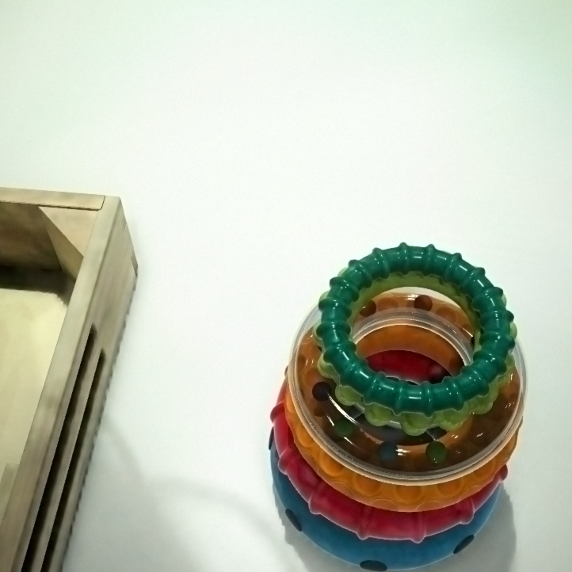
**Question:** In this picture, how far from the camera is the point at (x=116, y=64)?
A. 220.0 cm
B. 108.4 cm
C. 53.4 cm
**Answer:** C

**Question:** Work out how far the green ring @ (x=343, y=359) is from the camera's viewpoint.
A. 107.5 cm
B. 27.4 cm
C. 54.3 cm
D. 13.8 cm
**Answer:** B

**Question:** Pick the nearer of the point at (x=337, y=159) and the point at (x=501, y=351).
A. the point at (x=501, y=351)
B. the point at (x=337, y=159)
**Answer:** A

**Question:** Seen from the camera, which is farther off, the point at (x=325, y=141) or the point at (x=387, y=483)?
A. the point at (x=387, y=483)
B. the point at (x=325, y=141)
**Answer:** B

